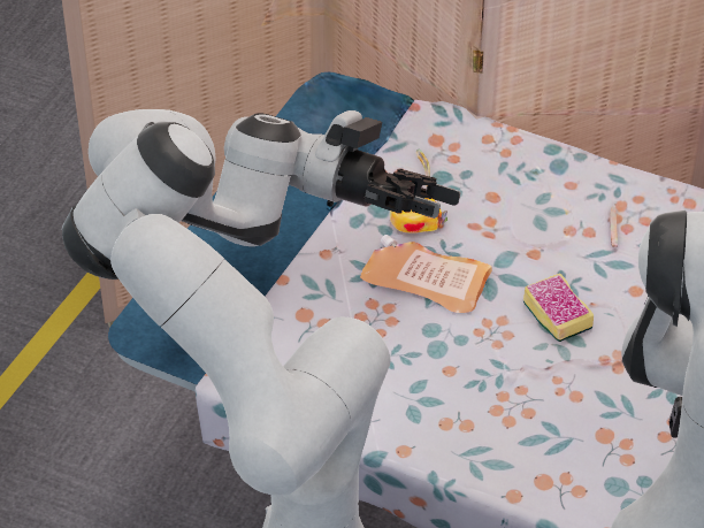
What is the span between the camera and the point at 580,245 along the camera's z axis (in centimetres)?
289.7

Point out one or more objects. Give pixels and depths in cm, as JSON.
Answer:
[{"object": "orange pouch", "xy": [459, 289], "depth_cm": 280.8}, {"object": "pink patterned rectangle", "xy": [549, 298], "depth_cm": 277.5}]

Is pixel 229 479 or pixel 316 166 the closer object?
pixel 316 166

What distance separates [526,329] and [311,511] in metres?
0.615

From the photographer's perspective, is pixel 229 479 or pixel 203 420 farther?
pixel 229 479

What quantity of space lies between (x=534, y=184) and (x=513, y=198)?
0.155ft

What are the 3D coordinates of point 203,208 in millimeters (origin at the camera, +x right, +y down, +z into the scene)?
(-197, -73, 2475)

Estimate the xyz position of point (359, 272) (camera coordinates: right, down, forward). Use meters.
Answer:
(0.011, 0.012, 2.861)

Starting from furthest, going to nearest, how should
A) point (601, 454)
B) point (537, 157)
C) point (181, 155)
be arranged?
1. point (537, 157)
2. point (601, 454)
3. point (181, 155)

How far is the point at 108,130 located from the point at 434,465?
0.675 metres

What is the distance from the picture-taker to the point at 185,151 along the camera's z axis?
7.241 feet

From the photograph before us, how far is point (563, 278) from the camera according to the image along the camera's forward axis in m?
2.806

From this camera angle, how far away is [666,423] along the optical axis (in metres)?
2.651

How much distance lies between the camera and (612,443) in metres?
2.627

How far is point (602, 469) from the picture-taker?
259.5 cm

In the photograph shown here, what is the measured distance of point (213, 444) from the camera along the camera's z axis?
2796 millimetres

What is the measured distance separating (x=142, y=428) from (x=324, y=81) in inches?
33.30

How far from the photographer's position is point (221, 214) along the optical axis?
253.2 centimetres
